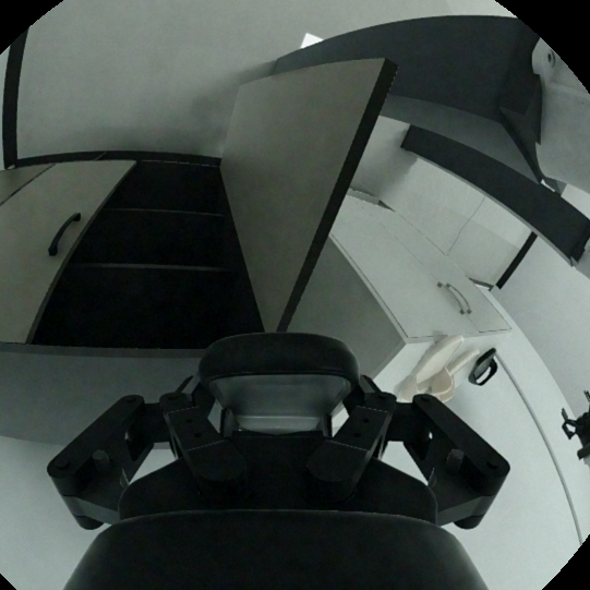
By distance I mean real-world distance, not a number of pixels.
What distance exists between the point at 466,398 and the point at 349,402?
0.991 metres

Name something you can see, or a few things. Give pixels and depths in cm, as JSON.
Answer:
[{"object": "white slipper", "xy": [419, 380], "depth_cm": 48.1}]

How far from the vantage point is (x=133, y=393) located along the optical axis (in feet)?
0.801

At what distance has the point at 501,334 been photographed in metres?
0.553

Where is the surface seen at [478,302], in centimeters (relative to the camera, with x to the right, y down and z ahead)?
(53.7, 1.2, 64.1)

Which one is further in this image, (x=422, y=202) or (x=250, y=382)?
(x=422, y=202)

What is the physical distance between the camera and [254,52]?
0.632 metres

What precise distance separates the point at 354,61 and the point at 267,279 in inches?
9.18

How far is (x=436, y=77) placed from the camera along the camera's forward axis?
187 mm

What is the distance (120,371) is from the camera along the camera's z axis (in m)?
0.213

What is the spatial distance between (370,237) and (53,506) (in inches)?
36.68

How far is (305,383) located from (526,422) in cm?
145.4

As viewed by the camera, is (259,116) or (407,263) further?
(407,263)

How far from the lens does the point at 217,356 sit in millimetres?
98

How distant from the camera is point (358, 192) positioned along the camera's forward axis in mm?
1150

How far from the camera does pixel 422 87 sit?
208mm

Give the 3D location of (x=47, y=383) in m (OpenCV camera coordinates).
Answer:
(-0.278, 0.094, 0.188)

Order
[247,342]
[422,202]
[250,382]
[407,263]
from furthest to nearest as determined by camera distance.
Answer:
[422,202] → [407,263] → [250,382] → [247,342]
